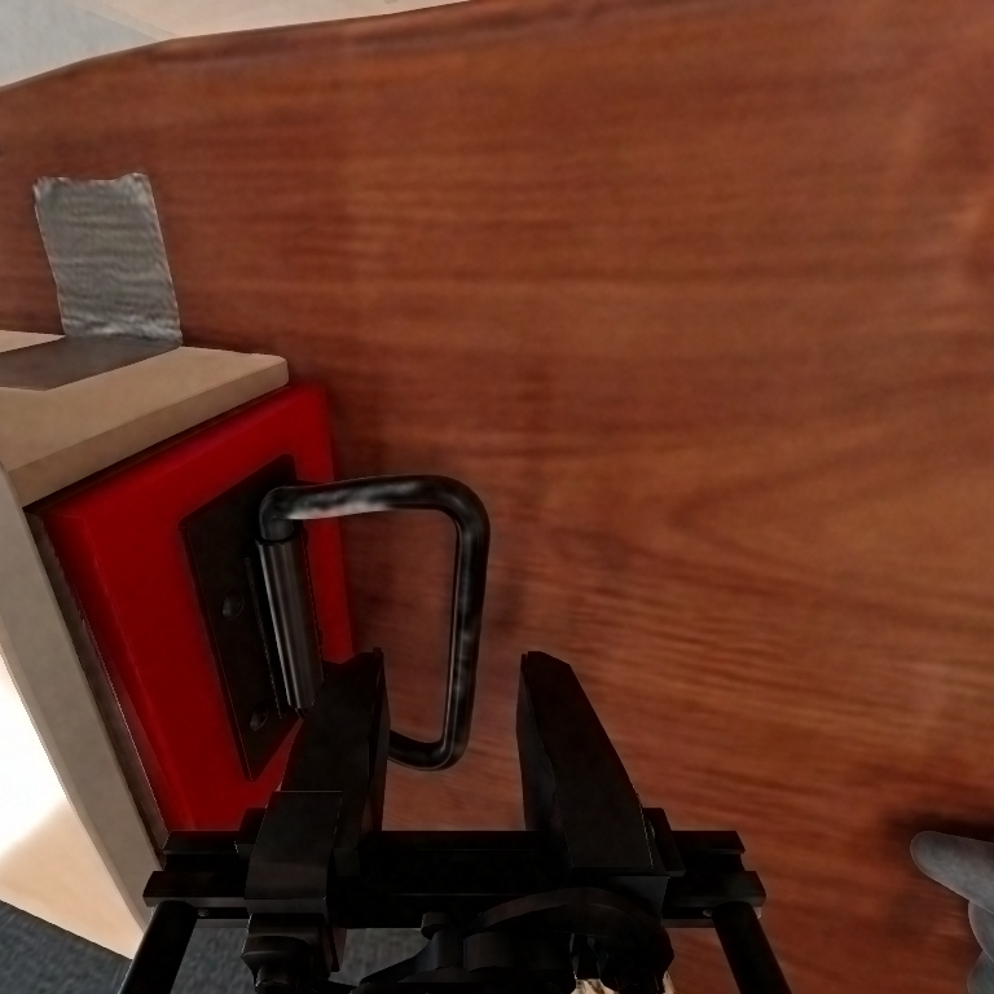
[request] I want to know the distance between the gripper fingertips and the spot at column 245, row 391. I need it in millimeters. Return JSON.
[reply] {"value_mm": 94}
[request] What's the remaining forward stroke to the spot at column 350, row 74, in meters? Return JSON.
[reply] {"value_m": 0.062}
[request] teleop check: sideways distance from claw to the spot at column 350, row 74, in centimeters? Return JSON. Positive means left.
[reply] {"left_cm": 2.4}
